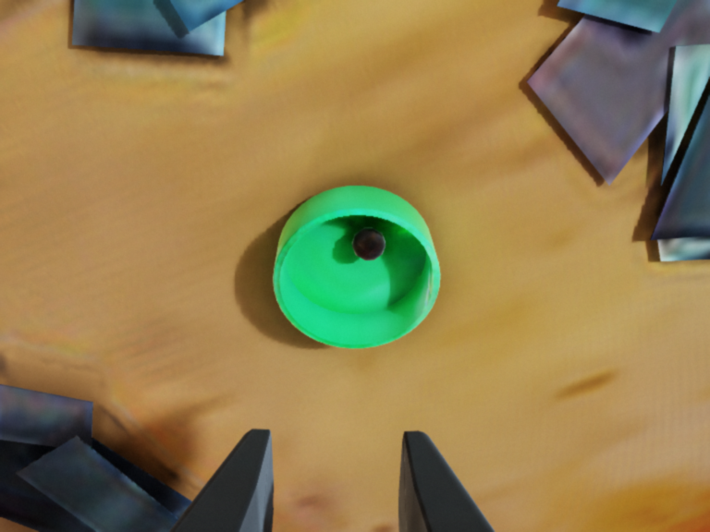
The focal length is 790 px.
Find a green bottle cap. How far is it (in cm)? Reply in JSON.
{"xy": [373, 308], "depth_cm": 15.6}
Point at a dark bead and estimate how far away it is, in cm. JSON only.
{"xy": [369, 249], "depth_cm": 14.1}
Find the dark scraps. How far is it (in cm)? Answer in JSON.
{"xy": [76, 489], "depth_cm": 17.3}
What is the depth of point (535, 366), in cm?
16.7
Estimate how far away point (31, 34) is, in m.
0.128
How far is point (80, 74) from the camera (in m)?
0.132
